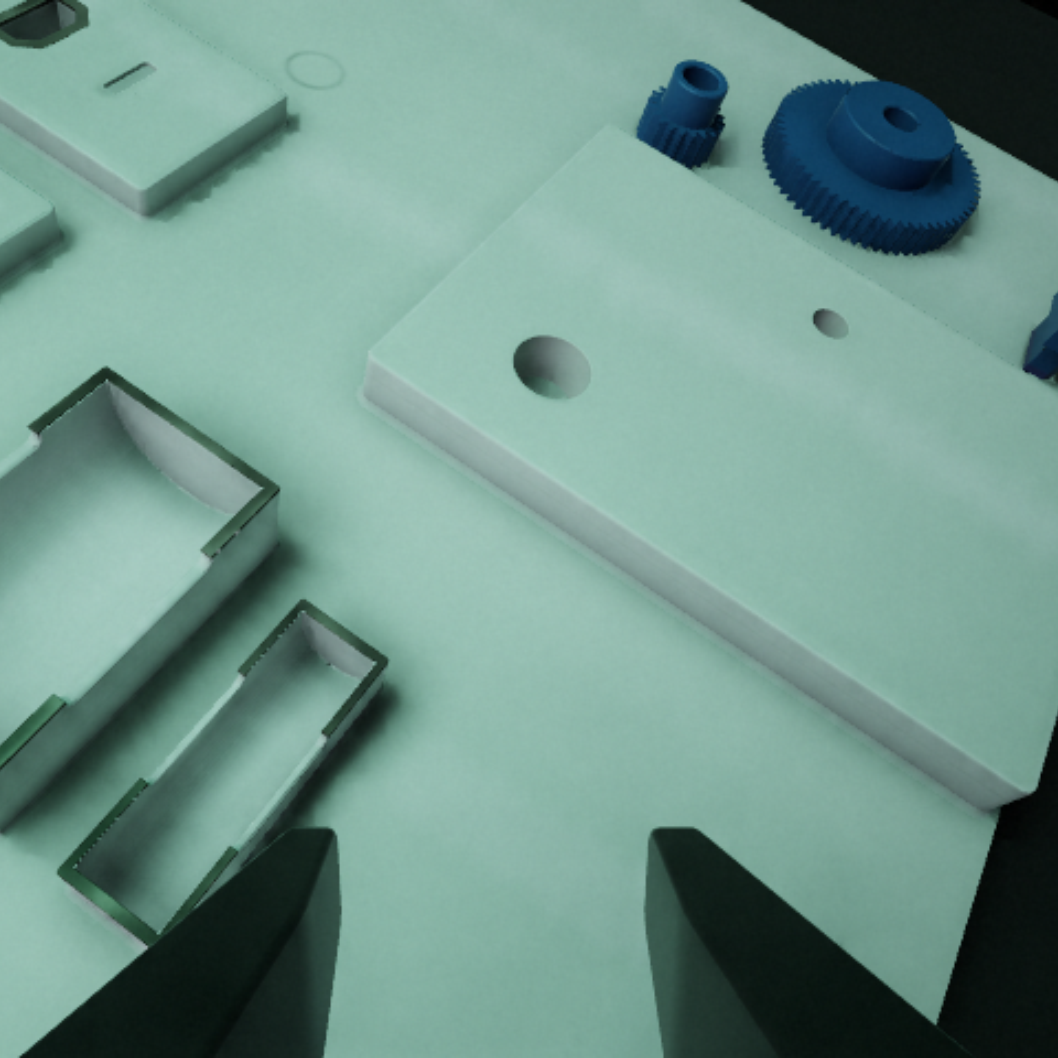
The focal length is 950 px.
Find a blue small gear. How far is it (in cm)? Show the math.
Pixel: (682, 137)
Endpoints: (652, 93), (722, 128)
Span in the image = √((722 − 652)² + (128 − 93)²) = 78 px
Actual span ≈ 2.1 cm
Depth = focal length × actual span / span in the image = 950 × 2.1 / 78 = 25.6 cm
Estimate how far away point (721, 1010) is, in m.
0.062
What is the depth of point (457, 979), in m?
0.148
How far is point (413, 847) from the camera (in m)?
0.157
